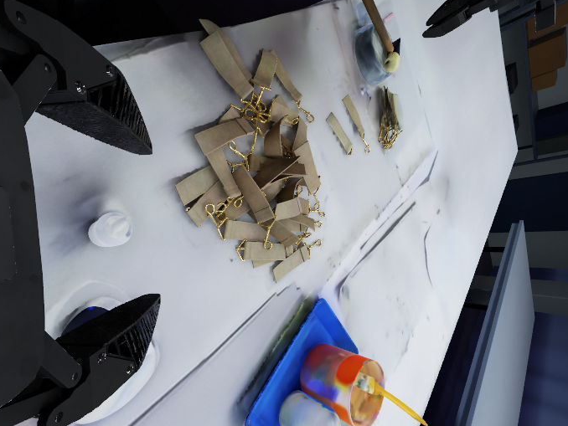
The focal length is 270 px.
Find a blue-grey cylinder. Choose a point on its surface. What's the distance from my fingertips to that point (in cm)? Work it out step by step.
Where the fingertips would meet: at (162, 225), depth ~ 19.8 cm
Blue-grey cylinder: at (371, 43), depth ~ 67.7 cm
Ahead = object depth - fingertip depth = 67.7 - 19.8 = 47.9 cm
Right of the fingertips ~ 36.2 cm
Down from the fingertips ~ -50.2 cm
Total distance = sqrt(ahead**2 + right**2 + down**2) = sqrt(47.9**2 + 36.2**2 + (-50.2)**2) = 78.3 cm
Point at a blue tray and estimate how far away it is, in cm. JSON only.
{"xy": [289, 380], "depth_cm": 56.0}
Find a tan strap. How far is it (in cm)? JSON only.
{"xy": [301, 255], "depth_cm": 57.2}
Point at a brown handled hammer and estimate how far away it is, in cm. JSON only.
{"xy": [368, 3], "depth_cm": 63.9}
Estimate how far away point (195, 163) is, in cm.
43.1
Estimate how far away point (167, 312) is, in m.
0.403
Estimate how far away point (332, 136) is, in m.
0.654
